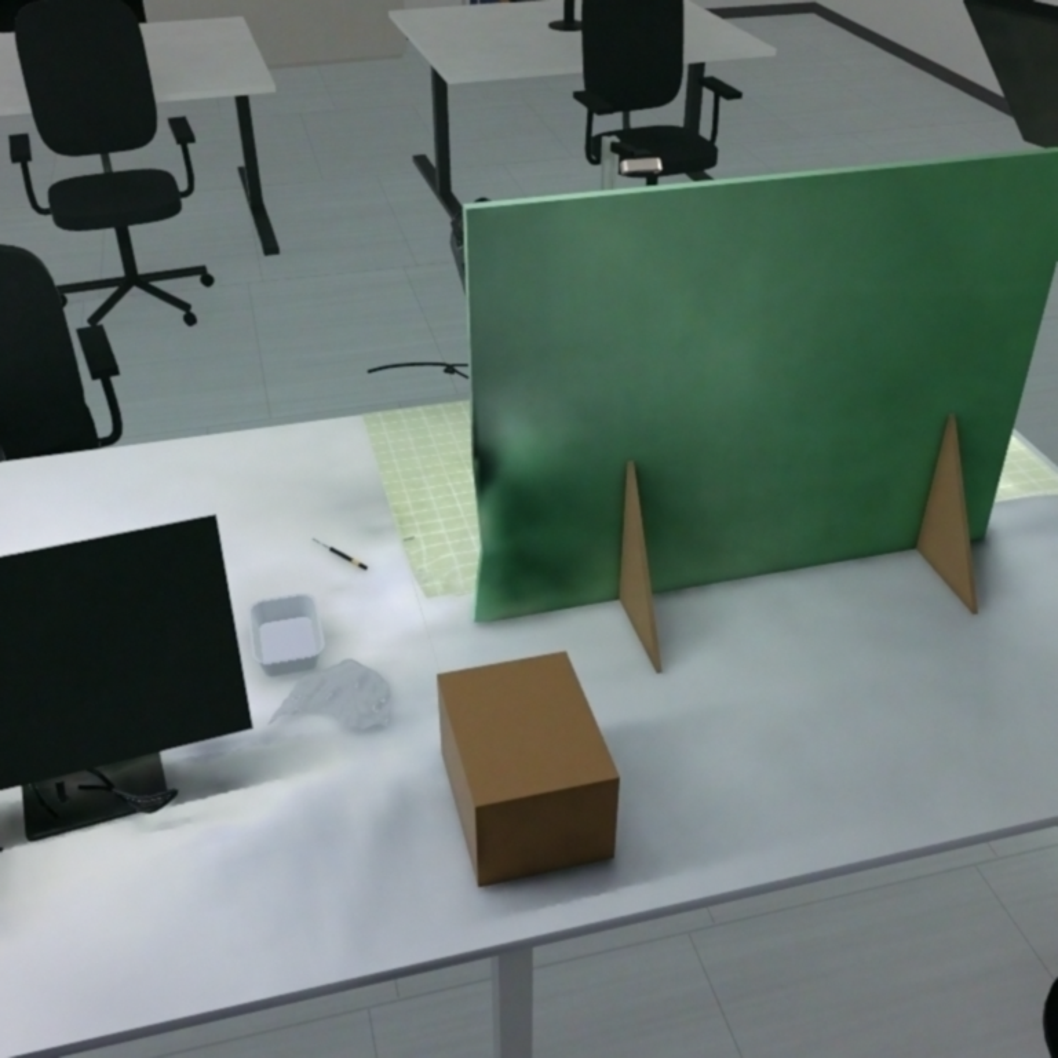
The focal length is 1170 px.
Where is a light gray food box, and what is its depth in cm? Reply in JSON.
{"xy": [278, 634], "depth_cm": 204.9}
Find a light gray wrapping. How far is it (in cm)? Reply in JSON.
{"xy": [361, 689], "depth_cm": 192.5}
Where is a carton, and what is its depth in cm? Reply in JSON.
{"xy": [551, 763], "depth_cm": 158.6}
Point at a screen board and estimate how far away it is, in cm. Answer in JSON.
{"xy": [813, 440], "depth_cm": 202.7}
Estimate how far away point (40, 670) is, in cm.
161.2
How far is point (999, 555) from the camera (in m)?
2.24
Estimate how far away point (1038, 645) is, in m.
2.03
